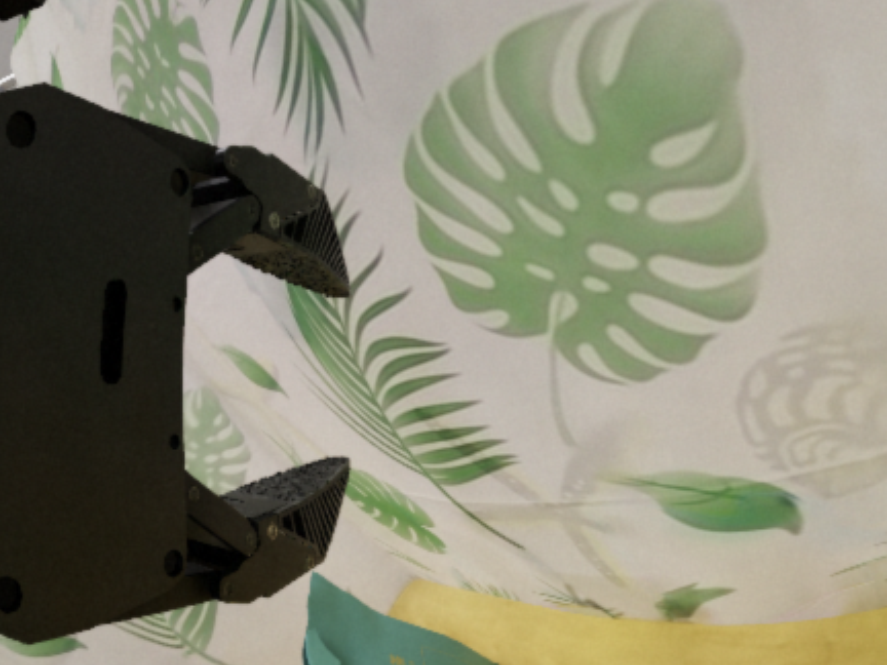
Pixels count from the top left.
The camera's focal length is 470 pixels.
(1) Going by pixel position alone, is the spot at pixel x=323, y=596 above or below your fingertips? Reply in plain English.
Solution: The spot at pixel x=323, y=596 appears below the fingertips in the photo.
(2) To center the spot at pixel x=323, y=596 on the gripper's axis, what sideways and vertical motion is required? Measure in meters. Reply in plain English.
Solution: To center the spot at pixel x=323, y=596 on the tool axis, the gripper moves 0.105 m to the left and 0.194 m down.
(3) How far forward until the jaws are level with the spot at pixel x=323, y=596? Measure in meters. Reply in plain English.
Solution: The forward distance from the fingertips along the approach axis to the spot at pixel x=323, y=596 is 0.150 m.
